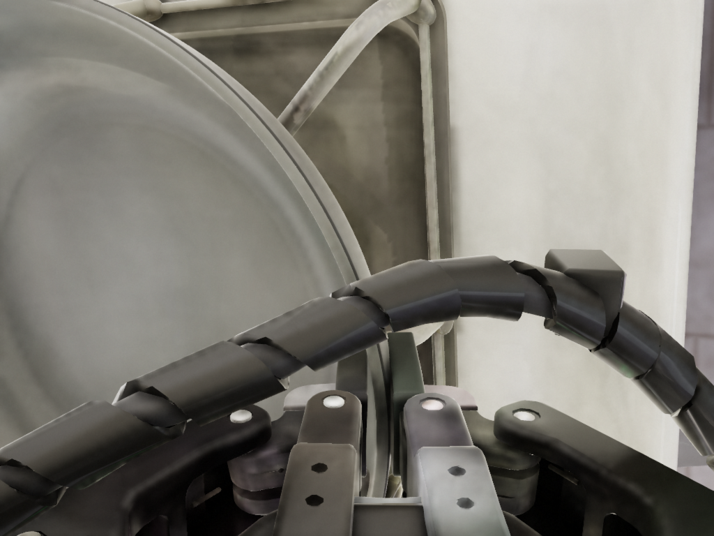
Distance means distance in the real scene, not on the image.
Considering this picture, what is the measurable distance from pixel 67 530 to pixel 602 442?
3.79 inches

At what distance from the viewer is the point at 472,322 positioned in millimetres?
264

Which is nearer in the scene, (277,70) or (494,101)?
(494,101)

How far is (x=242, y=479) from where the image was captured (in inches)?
6.05

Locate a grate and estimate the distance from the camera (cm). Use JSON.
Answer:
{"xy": [357, 28], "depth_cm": 21.3}

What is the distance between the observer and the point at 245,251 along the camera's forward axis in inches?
9.16

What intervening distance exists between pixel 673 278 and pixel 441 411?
4.06 inches

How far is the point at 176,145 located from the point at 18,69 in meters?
0.054

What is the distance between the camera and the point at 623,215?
0.732ft

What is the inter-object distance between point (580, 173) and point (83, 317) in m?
0.174

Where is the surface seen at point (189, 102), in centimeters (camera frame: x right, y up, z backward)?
(-4.8, 4.8, -22.0)

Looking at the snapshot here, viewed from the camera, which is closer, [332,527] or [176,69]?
[332,527]

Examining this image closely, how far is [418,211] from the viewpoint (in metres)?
0.282

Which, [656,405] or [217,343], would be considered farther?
[656,405]

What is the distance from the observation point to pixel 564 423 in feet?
0.499

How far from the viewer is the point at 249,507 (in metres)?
0.156

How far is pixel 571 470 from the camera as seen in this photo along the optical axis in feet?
0.469

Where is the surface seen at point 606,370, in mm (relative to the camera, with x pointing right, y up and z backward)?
(78, -32, -240)
